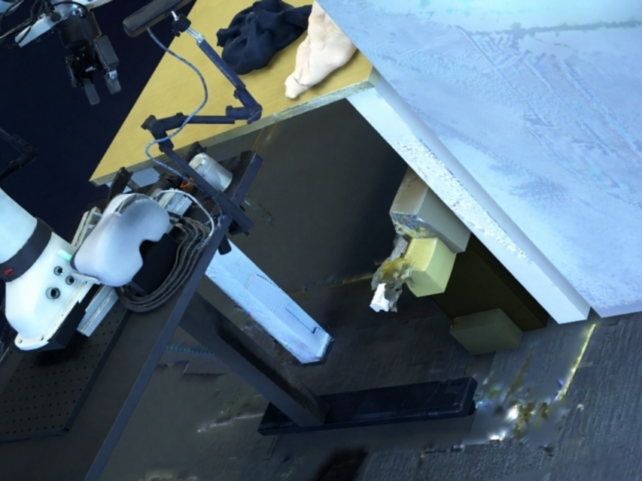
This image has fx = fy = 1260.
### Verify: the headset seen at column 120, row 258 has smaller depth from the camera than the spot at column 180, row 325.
yes

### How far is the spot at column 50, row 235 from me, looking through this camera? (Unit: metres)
Depth: 2.38 m.

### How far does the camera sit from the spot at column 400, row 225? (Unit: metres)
The camera is 2.62 m from the spot at column 400, row 225.

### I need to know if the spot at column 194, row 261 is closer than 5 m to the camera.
yes

